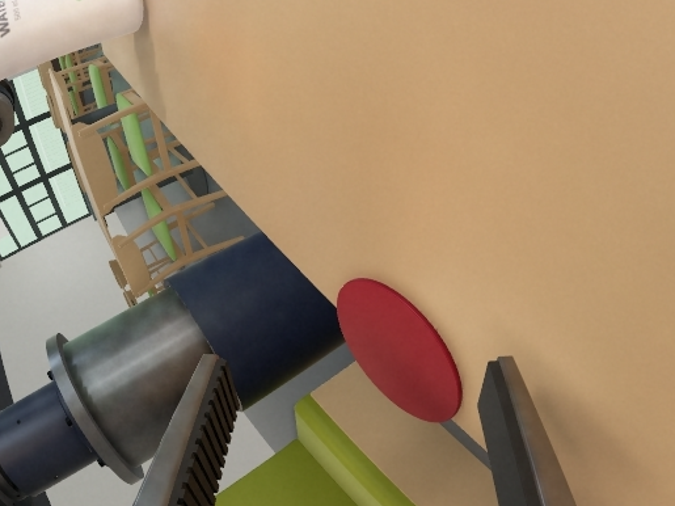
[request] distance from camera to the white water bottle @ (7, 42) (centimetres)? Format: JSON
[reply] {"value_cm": 24.9}
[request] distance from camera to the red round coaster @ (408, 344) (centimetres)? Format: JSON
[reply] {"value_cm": 21.1}
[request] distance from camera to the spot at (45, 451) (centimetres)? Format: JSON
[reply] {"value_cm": 35.2}
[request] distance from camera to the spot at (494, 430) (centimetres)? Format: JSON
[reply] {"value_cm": 10.5}
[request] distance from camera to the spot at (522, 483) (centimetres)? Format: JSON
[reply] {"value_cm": 8.1}
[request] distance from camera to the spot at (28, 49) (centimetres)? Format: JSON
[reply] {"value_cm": 26.6}
